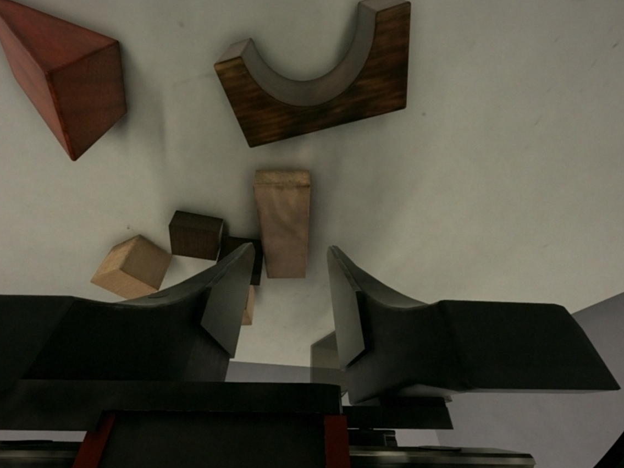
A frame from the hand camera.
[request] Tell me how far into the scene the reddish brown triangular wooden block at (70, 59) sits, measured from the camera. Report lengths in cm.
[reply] Close to 7.0 cm.
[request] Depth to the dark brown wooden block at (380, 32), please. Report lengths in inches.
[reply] I'd estimate 2.8 in.
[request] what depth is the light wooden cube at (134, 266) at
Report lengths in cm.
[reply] Approximately 16.0 cm.
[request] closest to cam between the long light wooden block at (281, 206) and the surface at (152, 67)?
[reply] the surface at (152, 67)
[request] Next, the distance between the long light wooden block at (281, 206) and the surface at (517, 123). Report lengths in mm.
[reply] Close to 127 mm.
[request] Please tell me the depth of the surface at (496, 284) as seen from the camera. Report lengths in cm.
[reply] I'd estimate 24.8 cm.
